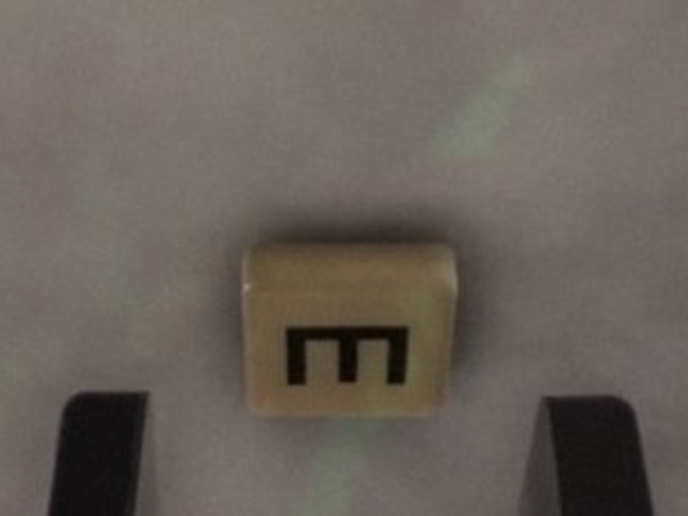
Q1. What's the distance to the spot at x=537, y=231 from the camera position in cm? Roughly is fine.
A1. 14 centimeters

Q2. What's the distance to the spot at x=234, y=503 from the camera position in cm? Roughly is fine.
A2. 16 centimeters

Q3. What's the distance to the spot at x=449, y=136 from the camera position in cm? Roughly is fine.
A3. 13 centimeters

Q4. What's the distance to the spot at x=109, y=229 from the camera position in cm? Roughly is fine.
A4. 14 centimeters

